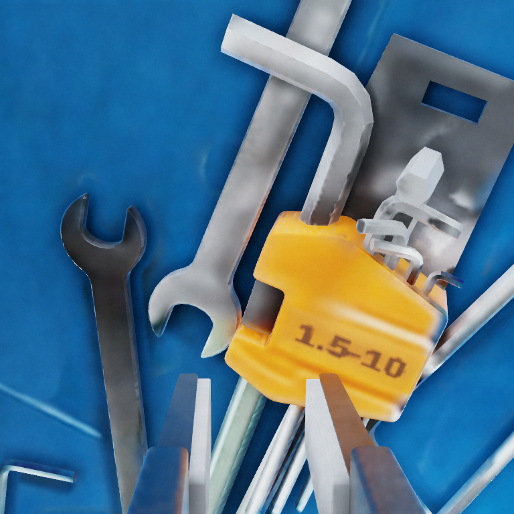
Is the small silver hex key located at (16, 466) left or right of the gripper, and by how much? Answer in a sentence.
My estimate is 3.1 inches left.
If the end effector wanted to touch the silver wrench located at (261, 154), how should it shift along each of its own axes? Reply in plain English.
To get to the silver wrench located at (261, 154): 0.1 inches right, 2.2 inches up and 1.7 inches forward.
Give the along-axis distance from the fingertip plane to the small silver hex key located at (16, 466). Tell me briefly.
About 3.1 inches along the axis.
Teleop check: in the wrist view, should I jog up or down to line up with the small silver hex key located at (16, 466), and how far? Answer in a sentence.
Shift 2.2 inches down to line up.
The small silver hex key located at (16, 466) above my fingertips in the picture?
No.
